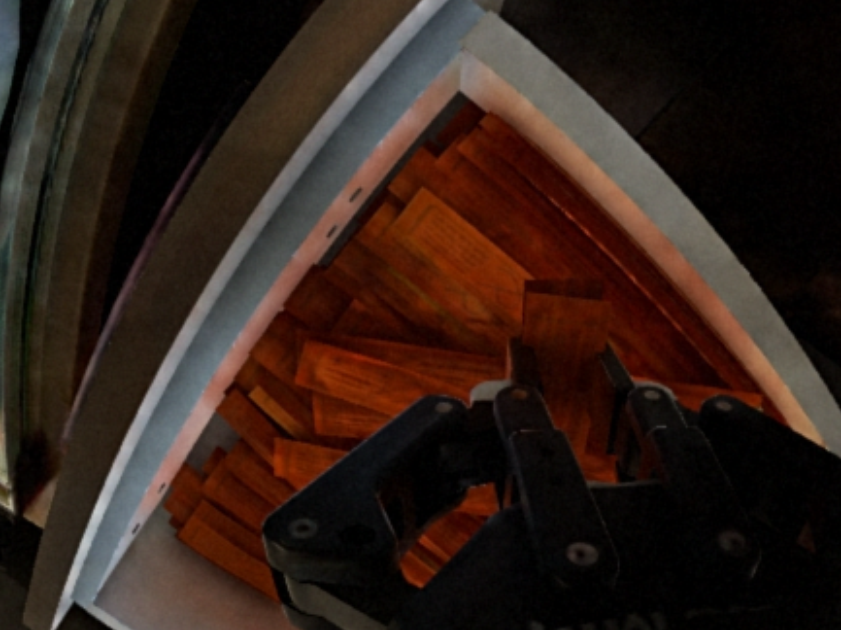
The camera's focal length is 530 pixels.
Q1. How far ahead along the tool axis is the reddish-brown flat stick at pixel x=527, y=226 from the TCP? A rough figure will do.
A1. 6 centimetres.

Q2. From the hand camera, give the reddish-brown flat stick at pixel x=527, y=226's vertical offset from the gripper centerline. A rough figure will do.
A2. Up 3 centimetres.

